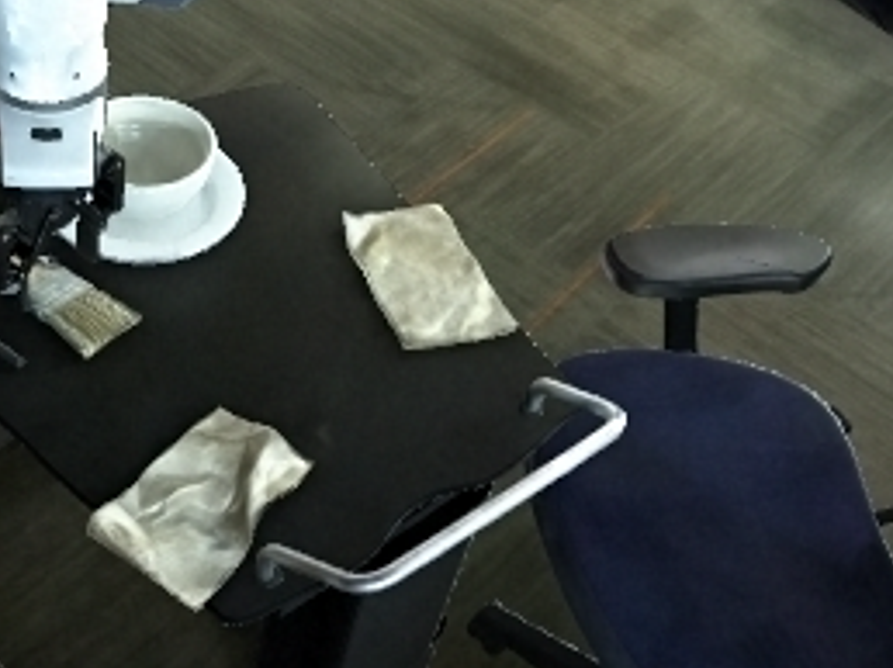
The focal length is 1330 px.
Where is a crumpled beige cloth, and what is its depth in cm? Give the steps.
Location: (205, 503)
Edge pixels: (152, 460), (252, 537)
Span in pixels = sqrt((252 - 152)^2 + (537 - 460)^2) = 126 px
Actual span: about 10.3 cm
Distance from the camera = focal length * actual span / span in pixels = 1330 * 10.3 / 126 = 108.7 cm
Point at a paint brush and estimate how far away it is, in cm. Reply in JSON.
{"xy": [81, 316], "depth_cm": 113.4}
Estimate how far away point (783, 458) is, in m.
1.398
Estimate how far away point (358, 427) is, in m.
1.103
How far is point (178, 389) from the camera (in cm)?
111.2
